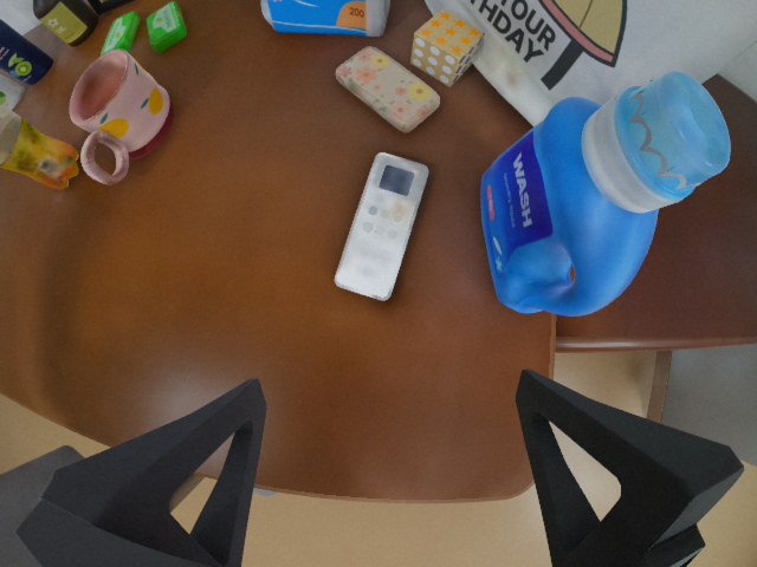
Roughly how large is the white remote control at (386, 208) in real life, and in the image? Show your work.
Real size ≈ 13.5 cm
Opposite edges: (360, 293), (403, 158)
Size in pixels = √((403 - 360)² + (293 - 158)²) = 142 px
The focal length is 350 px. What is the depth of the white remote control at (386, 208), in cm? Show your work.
Distance = focal length × real size / size in pixels = 350 × 13.5 / 142 = 33.3 cm
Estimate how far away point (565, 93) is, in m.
0.254
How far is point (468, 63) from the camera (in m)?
0.323
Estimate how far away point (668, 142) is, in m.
0.096
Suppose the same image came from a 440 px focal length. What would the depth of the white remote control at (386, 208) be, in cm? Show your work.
Distance = focal length × real size / size in pixels = 440 × 13.5 / 142 = 41.8 cm
